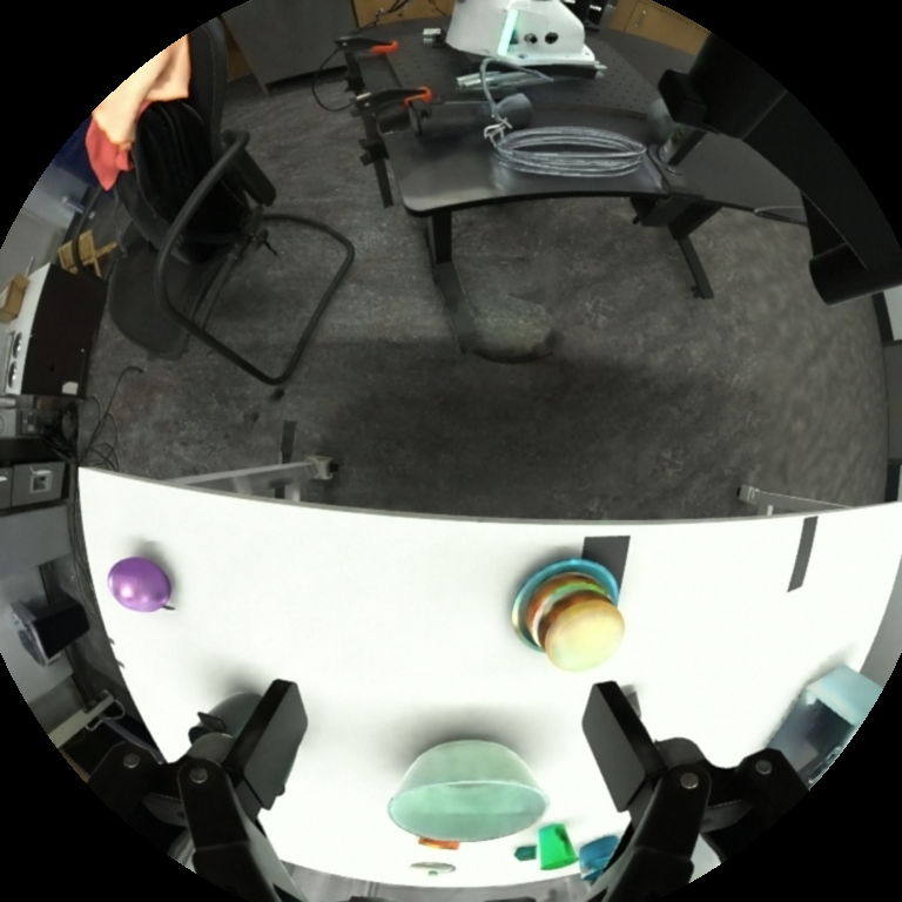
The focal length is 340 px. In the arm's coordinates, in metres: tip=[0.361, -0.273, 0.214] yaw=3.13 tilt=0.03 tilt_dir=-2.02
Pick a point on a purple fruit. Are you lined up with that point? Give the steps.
Purple fruit: pixel (152, 584)
Going straight down, the gripper lands at: (446, 538)
Offset right in the image: about -0.295 m
Offset up in the image: about -0.063 m
Image right, in the arm's axes = (cos(yaw), sin(yaw)) = (cos(3.13), sin(3.13)) = (-1.000, 0.012)
Image up, in the arm's axes = (-sin(yaw), cos(yaw)) = (-0.012, -1.000)
Move = offset right * image right + offset up * image up = -0.295 * (-1.000, 0.012) + (-0.063) * (-0.012, -1.000) = (0.296, 0.059) m
Goal = tip + move = (0.361, -0.273) + (0.296, 0.059) = (0.657, -0.214) m
Distance to move = sqrt(0.296^2 + 0.059^2) = 0.302 m
Lined up (within 0.02 m)? 0.302 >= 0.02, so no
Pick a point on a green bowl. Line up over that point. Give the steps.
Green bowl: pixel (489, 776)
Going straight down, the gripper lands at: (446, 538)
Offset right in the image: about 0.036 m
Offset up in the image: about -0.214 m
Image right, in the arm's axes = (cos(yaw), sin(yaw)) = (cos(3.13), sin(3.13)) = (-1.000, 0.012)
Image up, in the arm's axes = (-sin(yaw), cos(yaw)) = (-0.012, -1.000)
Move = offset right * image right + offset up * image up = 0.036 * (-1.000, 0.012) + (-0.214) * (-0.012, -1.000) = (-0.033, 0.214) m
Goal = tip + move = (0.361, -0.273) + (-0.033, 0.214) = (0.328, -0.059) m
Distance to move = sqrt((-0.033)^2 + 0.214^2) = 0.217 m
Lined up already (within 0.02 m)? 0.217 >= 0.02, so no
